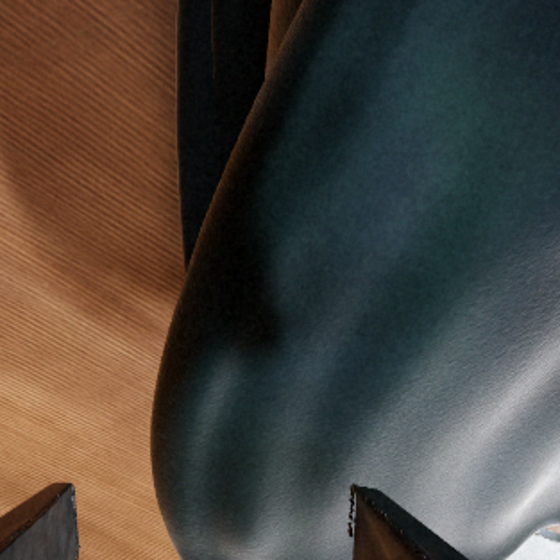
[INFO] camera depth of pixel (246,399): 11.3 centimetres
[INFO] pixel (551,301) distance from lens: 10.0 centimetres
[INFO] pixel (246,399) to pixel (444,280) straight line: 4.6 centimetres
